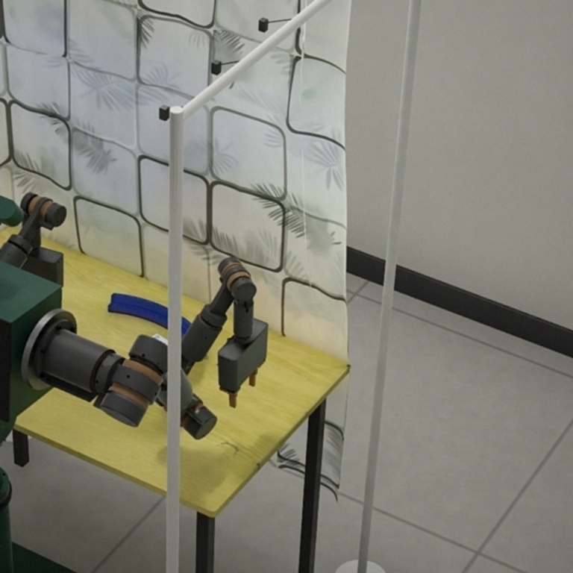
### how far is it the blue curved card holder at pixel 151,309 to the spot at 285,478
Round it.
88cm

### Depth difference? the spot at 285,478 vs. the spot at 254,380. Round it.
104cm

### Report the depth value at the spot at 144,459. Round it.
412cm

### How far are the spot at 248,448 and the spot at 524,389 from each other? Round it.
156cm

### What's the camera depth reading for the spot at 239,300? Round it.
394cm

